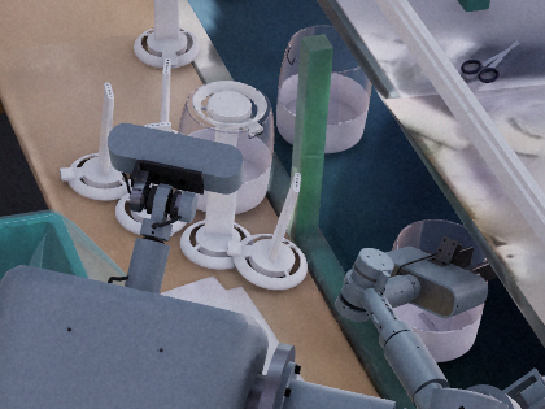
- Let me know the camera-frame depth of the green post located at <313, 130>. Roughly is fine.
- 11 feet
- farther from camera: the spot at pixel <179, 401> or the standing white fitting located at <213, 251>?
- the standing white fitting located at <213, 251>
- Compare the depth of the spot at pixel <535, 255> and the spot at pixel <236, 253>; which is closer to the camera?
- the spot at pixel <535, 255>
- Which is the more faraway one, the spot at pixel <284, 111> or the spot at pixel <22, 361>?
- the spot at pixel <284, 111>
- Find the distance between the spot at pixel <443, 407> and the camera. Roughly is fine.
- 8 feet
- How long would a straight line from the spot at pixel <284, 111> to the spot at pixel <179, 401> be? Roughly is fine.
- 5 feet
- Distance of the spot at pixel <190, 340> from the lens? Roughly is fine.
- 8 feet
